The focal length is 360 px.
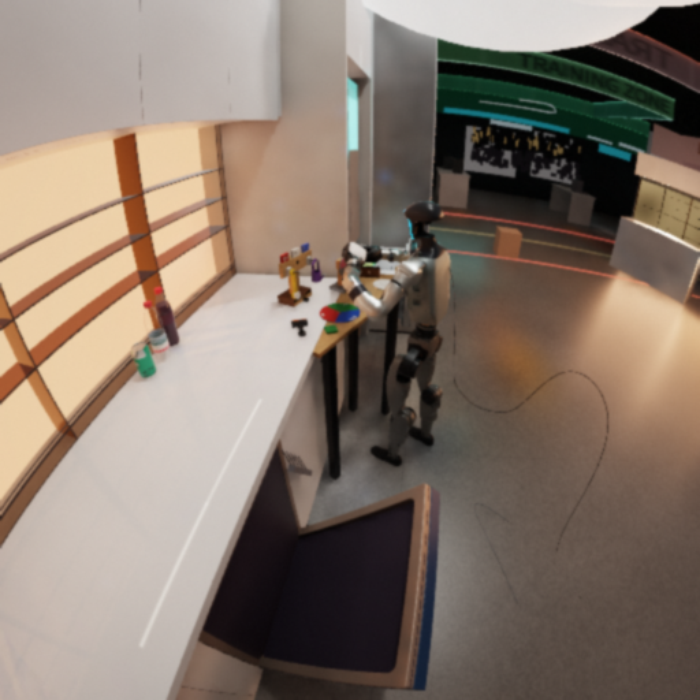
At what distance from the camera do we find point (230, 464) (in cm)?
81.9

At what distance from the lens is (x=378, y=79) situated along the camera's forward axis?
1838mm

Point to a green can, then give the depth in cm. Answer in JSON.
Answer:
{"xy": [142, 349], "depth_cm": 103.7}

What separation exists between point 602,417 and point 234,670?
2.518 metres

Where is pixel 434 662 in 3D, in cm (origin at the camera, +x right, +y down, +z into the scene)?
(32.4, 120.4, 97.9)

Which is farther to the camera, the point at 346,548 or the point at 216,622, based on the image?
the point at 346,548

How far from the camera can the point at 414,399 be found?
225.5 cm

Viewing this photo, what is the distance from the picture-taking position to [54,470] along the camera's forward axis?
73.1 centimetres

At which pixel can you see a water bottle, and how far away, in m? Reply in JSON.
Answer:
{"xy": [151, 321], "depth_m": 1.073}

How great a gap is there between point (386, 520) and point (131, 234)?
133.7cm

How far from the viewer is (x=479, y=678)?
2.931 ft

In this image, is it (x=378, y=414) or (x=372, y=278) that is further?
(x=378, y=414)

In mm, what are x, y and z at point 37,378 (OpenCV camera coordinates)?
(-851, 76, 710)

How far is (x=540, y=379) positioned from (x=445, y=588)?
5.665 ft

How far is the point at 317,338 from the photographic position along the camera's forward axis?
1.287 metres

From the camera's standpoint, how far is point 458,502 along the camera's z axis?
1.618 metres

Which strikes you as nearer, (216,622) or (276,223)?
(216,622)

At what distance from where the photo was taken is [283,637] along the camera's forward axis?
0.909 m

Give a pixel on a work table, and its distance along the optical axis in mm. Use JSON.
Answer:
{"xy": [330, 393], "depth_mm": 1405}

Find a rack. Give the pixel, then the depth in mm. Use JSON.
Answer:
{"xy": [302, 263], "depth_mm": 1470}

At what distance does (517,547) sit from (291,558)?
1.032 metres

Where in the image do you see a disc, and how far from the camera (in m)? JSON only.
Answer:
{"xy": [337, 309], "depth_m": 1.454}
